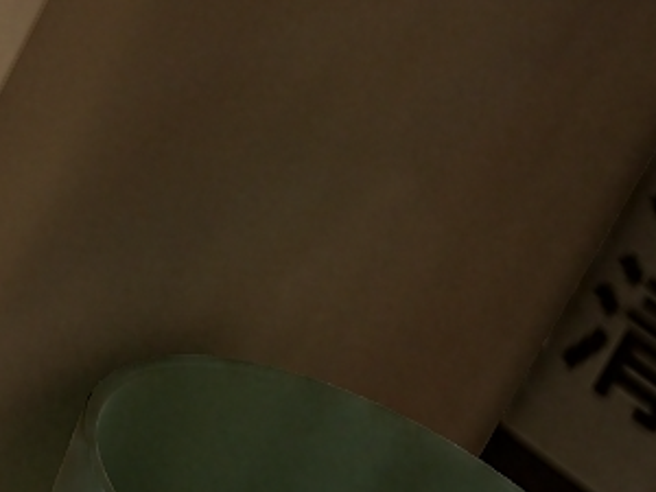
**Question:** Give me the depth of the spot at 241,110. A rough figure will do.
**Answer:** approx. 49 cm

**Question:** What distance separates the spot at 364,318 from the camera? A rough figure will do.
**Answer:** approx. 57 cm

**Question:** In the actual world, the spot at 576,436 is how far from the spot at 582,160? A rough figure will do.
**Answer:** approx. 5 cm

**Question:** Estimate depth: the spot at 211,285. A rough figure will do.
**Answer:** approx. 51 cm

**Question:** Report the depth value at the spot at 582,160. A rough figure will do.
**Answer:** approx. 60 cm

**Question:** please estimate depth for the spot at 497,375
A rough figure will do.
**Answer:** approx. 63 cm

